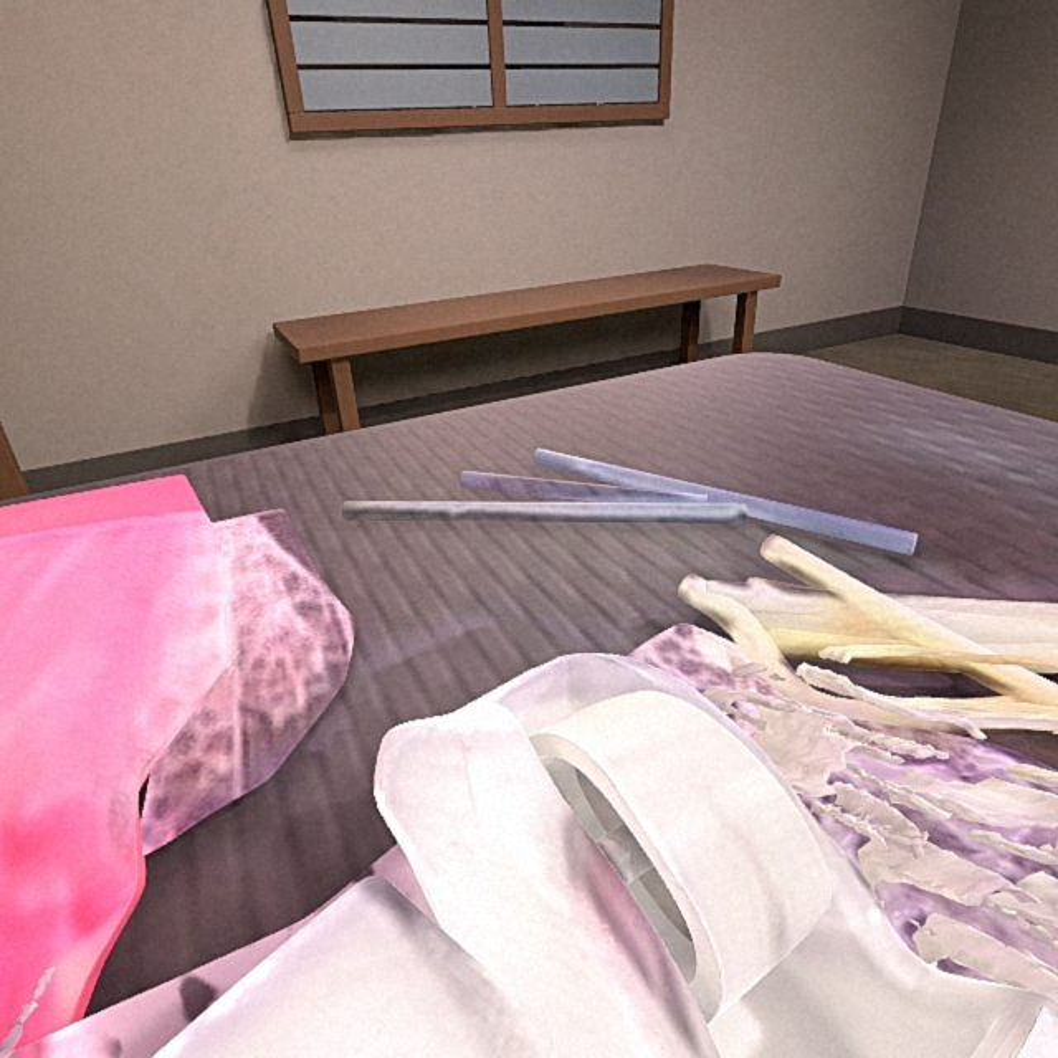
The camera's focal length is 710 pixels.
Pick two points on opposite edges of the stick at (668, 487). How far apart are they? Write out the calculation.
Physical span ≈ 15.5 cm
Edge pixels: (532, 456), (915, 544)
Span in the image = √((915 − 532)² + (544 − 456)²) = 393 px
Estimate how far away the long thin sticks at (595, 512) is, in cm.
27.2
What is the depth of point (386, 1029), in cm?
6.8
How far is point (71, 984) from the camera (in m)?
0.108
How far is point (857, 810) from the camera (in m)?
0.130
